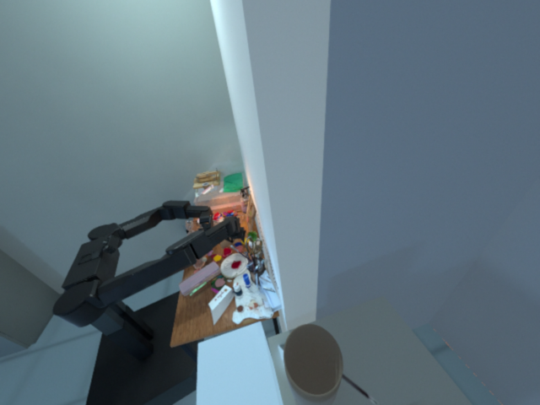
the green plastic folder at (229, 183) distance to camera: 1.48 metres
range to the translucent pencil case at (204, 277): 0.98 metres
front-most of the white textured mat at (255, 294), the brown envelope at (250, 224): The white textured mat
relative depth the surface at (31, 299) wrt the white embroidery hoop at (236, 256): 0.52 metres
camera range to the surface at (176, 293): 1.54 metres
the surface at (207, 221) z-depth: 1.19 metres
